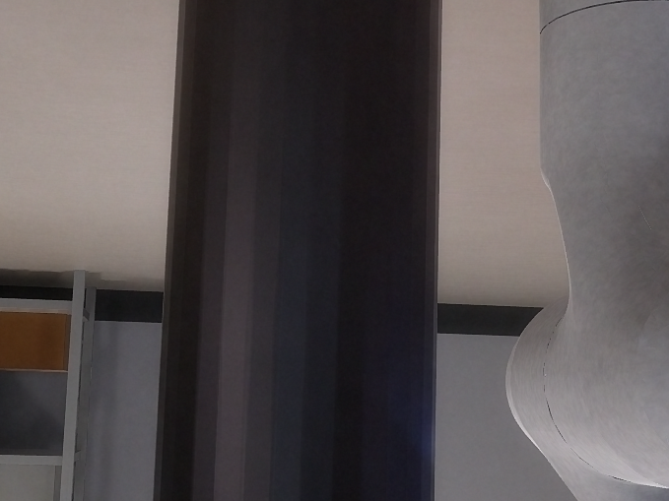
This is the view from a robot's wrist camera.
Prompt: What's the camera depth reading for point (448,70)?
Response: 1227 mm

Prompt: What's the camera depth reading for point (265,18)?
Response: 76 mm

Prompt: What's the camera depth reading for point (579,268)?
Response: 567 mm

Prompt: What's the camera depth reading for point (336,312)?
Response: 74 mm

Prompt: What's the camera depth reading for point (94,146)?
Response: 1638 mm

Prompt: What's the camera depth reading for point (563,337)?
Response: 584 mm

